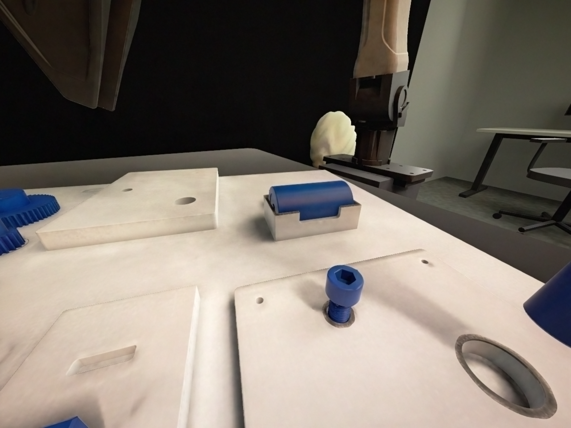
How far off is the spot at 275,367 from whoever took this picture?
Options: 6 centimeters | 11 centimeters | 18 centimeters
6 centimeters
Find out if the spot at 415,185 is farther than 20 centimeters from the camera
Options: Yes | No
Yes
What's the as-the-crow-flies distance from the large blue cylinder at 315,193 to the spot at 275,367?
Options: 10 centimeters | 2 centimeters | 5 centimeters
10 centimeters
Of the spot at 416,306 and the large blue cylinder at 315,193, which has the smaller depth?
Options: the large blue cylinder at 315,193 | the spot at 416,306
the spot at 416,306
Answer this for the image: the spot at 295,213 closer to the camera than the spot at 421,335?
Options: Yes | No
No
